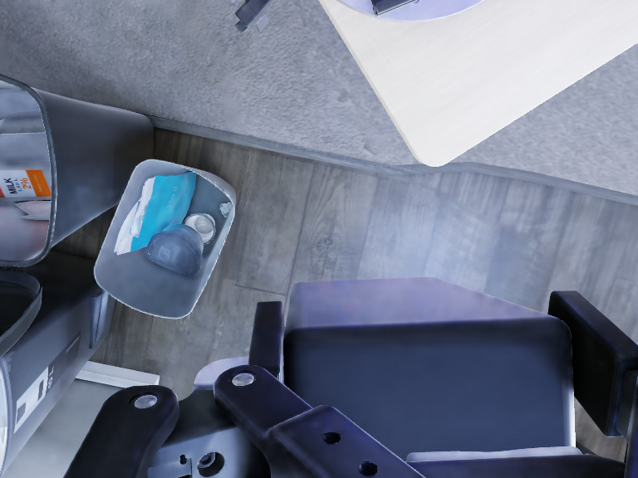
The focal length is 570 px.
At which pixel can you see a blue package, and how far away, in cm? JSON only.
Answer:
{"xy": [139, 229], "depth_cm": 111.2}

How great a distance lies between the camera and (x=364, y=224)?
1.338 m

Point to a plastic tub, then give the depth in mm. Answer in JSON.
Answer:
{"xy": [179, 243], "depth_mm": 1193}

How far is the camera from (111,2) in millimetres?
1234

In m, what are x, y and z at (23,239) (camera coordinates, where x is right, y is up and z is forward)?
(-0.440, -0.001, 0.850)

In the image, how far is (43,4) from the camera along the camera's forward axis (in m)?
1.234

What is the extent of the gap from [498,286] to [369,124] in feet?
1.632

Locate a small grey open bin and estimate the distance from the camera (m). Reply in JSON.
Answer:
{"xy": [164, 286], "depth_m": 1.171}

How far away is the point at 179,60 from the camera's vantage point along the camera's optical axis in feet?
4.129

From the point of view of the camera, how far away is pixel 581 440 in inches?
57.12

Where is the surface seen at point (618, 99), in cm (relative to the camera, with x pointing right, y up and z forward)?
(67.2, 31.2, 127.8)

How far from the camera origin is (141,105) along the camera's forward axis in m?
1.278

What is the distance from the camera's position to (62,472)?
100.2 cm

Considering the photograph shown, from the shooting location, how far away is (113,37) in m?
1.248

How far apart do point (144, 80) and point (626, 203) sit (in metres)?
1.142

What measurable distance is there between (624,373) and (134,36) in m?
1.306

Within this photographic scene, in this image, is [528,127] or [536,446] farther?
[528,127]

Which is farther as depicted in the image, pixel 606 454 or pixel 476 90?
pixel 606 454

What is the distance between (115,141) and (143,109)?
289mm

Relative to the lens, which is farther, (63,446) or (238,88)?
(238,88)
